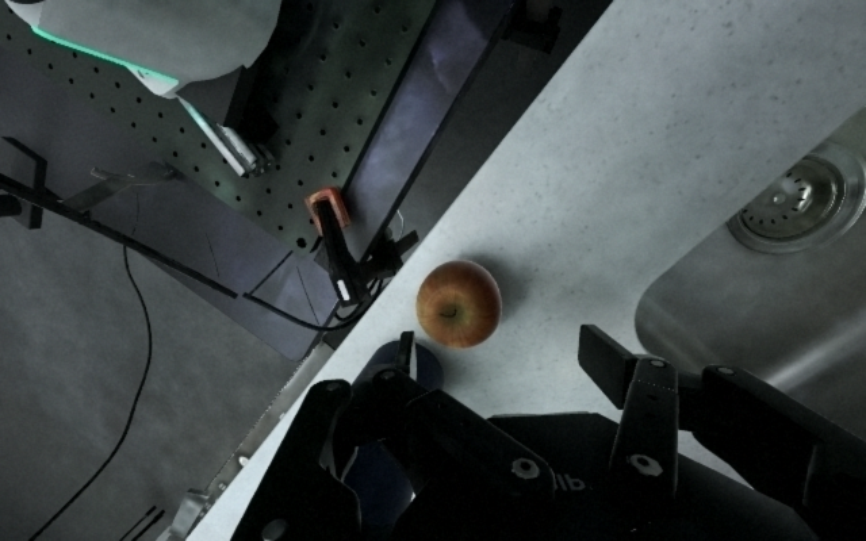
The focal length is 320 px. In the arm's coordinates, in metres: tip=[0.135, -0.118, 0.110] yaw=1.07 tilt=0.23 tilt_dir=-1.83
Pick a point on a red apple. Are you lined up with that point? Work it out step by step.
Red apple: pixel (471, 306)
Where the gripper would land: (496, 302)
Offset right in the image ≈ -0.016 m
Offset up in the image ≈ -0.001 m
Image right, in the arm's axes = (cos(yaw), sin(yaw)) = (cos(1.07), sin(1.07)) = (0.480, 0.877)
Image up, in the arm's axes = (-sin(yaw), cos(yaw)) = (-0.877, 0.480)
Move = offset right × image right + offset up × image up = -0.016 × (0.480, 0.877) + (-0.001) × (-0.877, 0.480) = (-0.007, -0.015) m
Goal = tip + move = (0.135, -0.118) + (-0.007, -0.015) = (0.128, -0.133) m
Distance to move = √((-0.007)² + (-0.015)²) = 0.017 m
Lined up (within 0.02 m)? 0.017 < 0.02, so yes
